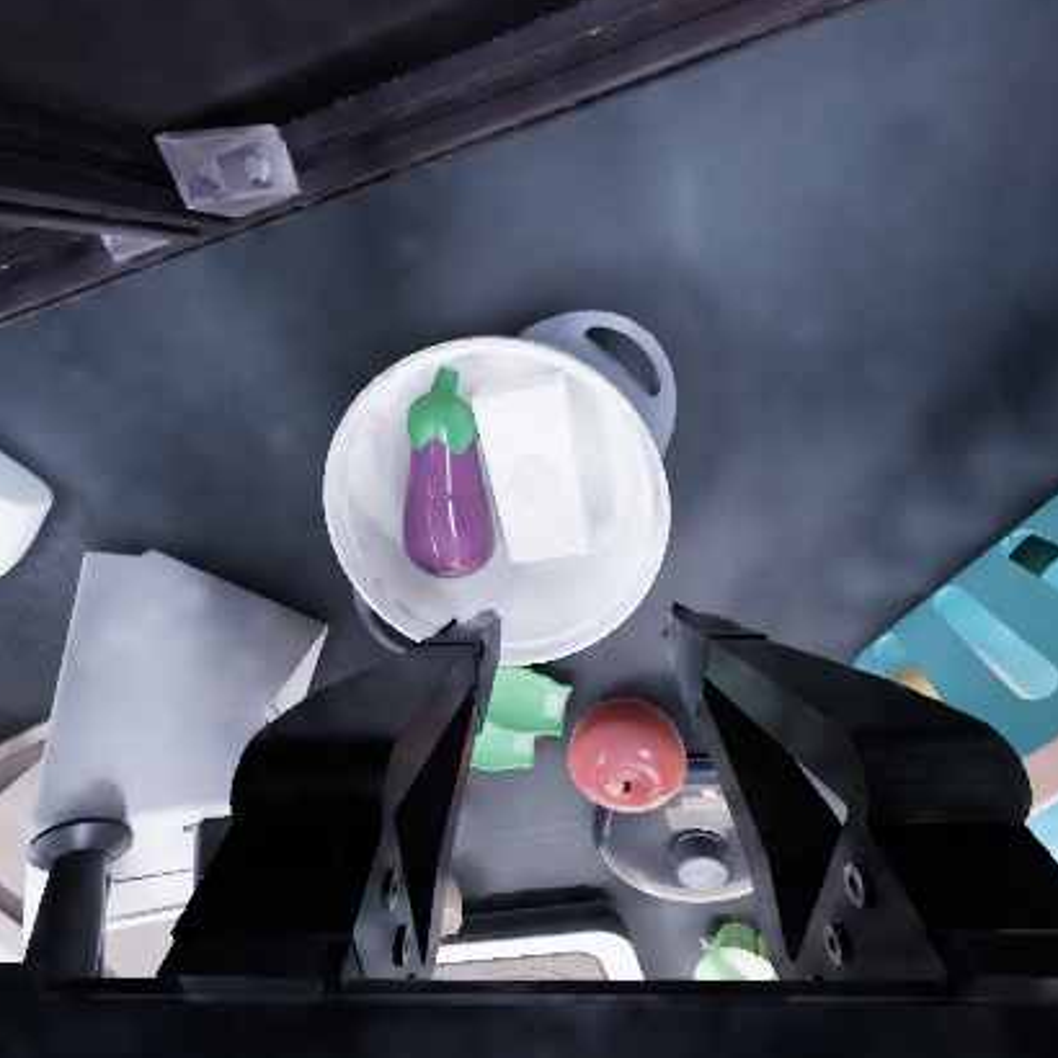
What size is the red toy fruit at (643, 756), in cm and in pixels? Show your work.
Actual size: about 5.4 cm
Endpoints: (568, 756), (686, 756)
Size in the image = 686 - 568 = 118 px
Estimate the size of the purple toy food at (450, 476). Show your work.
Actual size: about 7.9 cm
Endpoints: (450, 366), (450, 580)
Size in the image = 580 - 366 = 214 px
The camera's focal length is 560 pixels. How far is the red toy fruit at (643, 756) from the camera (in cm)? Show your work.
Depth = focal length * actual size / size in the image = 560 * 5.4 / 118 = 25.6 cm
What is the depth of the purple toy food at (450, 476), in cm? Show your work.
Depth = focal length * actual size / size in the image = 560 * 7.9 / 214 = 20.7 cm
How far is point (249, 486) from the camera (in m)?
0.254
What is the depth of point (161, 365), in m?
0.233
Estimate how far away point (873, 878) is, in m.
0.067
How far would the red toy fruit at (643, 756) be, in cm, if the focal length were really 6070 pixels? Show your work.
Depth = focal length * actual size / size in the image = 6070 * 5.4 / 118 = 277.8 cm
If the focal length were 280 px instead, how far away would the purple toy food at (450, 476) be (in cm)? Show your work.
Depth = focal length * actual size / size in the image = 280 * 7.9 / 214 = 10.3 cm
